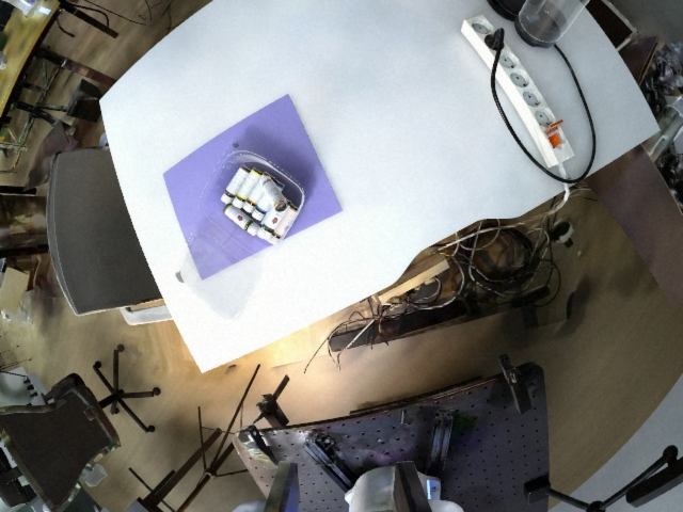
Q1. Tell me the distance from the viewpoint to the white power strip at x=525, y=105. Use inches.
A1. 17.7 inches

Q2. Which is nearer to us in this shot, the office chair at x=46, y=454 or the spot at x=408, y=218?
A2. the spot at x=408, y=218

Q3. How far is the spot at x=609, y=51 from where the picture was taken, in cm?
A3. 42.7 centimetres

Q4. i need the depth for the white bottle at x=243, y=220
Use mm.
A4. 560 millimetres

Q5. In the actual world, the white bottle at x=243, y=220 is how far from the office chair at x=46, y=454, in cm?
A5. 148.5 centimetres

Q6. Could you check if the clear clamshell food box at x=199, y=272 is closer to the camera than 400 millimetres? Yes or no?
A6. no

